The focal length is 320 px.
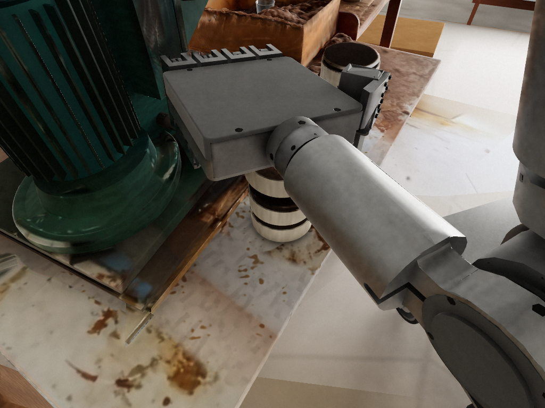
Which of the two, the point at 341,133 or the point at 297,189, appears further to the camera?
the point at 341,133

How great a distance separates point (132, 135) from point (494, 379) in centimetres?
46.3

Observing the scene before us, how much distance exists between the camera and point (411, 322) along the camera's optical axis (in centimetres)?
109.3

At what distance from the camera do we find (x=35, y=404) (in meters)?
0.608

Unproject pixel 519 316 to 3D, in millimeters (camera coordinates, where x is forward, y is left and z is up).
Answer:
(103, -79, -36)

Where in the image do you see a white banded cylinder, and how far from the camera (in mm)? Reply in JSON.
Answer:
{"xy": [275, 231], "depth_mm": 446}

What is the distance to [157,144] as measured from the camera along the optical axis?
0.511 m

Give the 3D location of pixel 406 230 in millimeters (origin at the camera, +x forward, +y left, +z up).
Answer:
(137, -57, -11)

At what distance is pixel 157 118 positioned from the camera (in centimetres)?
51.2

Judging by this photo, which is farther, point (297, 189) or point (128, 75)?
point (128, 75)

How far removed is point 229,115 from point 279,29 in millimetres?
619

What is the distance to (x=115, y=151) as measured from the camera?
0.433m

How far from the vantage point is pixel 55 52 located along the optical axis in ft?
1.029

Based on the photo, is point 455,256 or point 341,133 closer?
point 455,256

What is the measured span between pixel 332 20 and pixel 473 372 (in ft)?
3.056

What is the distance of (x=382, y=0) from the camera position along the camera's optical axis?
3.528 feet

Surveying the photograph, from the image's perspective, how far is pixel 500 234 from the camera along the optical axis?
0.896 m

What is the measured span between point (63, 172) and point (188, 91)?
0.847ft
